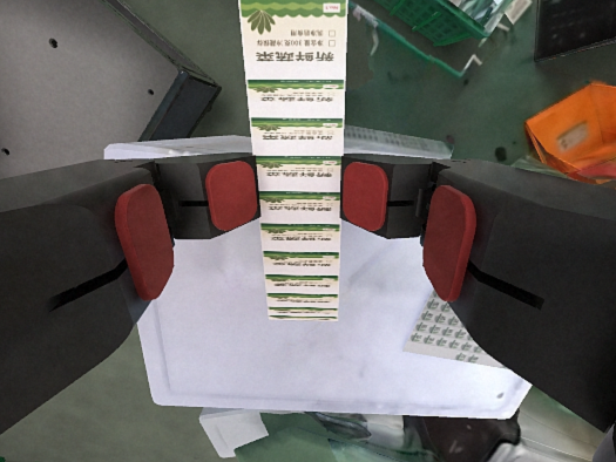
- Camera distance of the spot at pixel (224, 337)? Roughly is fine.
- 34 centimeters
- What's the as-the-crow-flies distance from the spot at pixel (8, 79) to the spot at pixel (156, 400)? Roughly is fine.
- 56 centimeters
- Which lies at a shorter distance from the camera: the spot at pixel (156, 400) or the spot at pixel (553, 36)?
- the spot at pixel (156, 400)
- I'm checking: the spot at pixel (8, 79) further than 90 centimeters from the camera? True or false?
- false
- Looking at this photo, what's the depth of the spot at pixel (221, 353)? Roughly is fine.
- 36 centimeters
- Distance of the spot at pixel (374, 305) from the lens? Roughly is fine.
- 31 centimeters
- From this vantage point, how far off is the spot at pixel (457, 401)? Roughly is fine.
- 38 centimeters
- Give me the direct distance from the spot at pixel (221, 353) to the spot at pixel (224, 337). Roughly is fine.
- 3 centimeters
